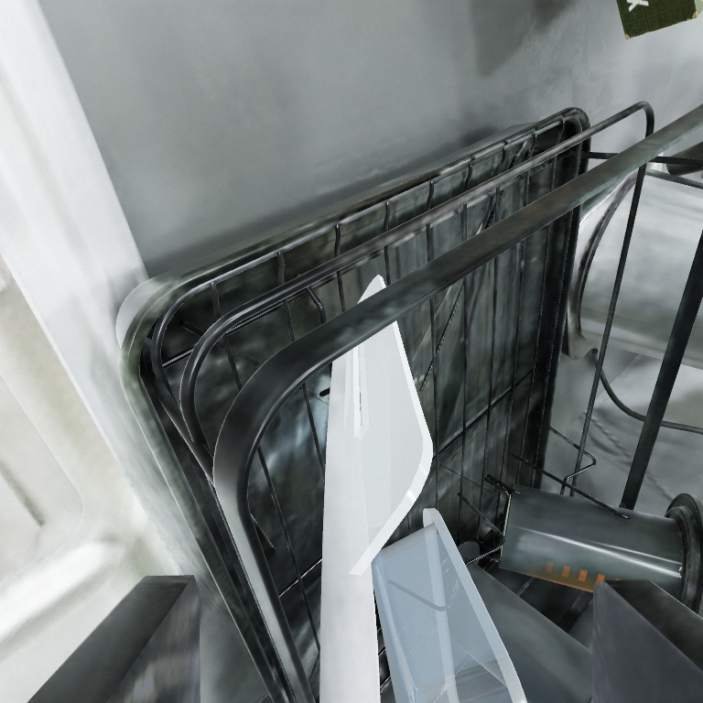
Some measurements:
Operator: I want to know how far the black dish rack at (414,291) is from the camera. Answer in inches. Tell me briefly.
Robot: From the lens, the black dish rack at (414,291) is about 4.7 in away.
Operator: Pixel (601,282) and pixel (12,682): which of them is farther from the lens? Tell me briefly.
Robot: Comparing pixel (12,682) and pixel (601,282), the more distant object is pixel (601,282).
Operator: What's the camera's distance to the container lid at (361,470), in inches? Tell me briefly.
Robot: In this image, the depth of the container lid at (361,470) is roughly 3.6 in.
